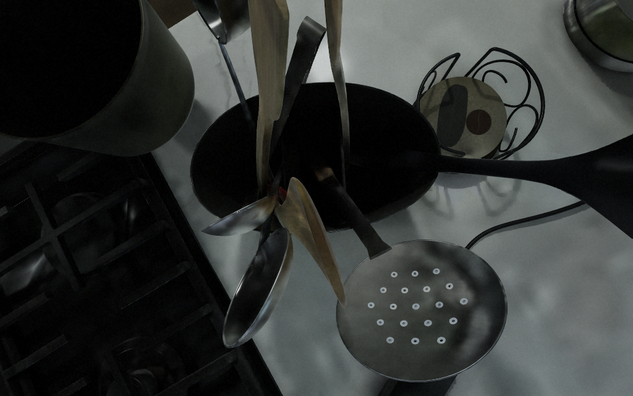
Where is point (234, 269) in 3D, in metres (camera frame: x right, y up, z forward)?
(-0.104, -0.090, 0.400)

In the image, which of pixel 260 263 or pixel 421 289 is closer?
pixel 421 289

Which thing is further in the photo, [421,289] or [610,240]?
[610,240]

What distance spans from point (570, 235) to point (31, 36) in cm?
61.3

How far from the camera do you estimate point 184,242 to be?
0.400m

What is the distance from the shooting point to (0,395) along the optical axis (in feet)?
1.267

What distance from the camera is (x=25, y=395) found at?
392mm

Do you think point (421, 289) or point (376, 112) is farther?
point (376, 112)

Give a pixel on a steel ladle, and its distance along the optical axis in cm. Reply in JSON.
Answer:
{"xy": [218, 14], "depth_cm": 21.1}

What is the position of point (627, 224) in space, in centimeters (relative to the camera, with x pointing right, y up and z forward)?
(13.6, -1.2, 13.8)

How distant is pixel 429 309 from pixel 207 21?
22.3 cm

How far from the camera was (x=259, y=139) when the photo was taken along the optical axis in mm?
240

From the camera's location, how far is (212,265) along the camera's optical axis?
40.3cm

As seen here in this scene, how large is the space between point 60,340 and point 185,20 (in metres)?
0.436

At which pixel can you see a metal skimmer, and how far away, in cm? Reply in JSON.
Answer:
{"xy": [358, 323], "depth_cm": 16.8}

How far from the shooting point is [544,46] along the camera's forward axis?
0.390 m

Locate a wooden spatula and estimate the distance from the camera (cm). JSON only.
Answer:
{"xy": [269, 47], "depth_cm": 13.6}

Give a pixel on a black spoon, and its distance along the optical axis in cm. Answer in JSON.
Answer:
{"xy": [598, 168], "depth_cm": 15.5}

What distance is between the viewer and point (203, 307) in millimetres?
366

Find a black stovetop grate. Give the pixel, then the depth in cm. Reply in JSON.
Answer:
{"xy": [190, 266], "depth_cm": 38.4}

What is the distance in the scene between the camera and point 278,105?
159mm

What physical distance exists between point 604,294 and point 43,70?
2.165ft

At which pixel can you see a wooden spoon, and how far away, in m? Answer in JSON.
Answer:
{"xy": [294, 206], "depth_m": 0.191}
